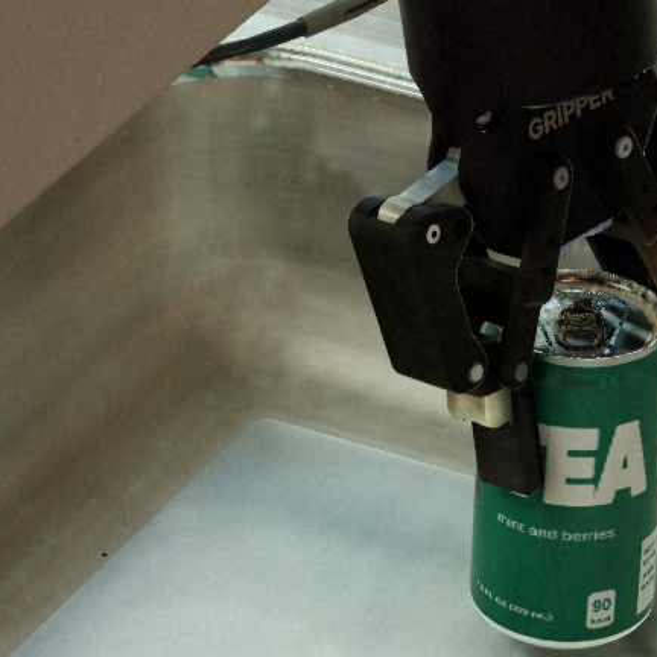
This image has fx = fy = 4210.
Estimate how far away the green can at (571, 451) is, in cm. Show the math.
Physical span ≈ 11.5 cm
Edges: (555, 649), (586, 269)
Apparent span = sqrt((586 - 555)^2 + (649 - 269)^2) = 381 px
Depth = focal length * physical span / apparent span = 4210 * 11.5 / 381 = 127.1 cm
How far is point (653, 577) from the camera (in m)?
1.280
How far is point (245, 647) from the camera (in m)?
1.294
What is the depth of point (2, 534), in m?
1.319
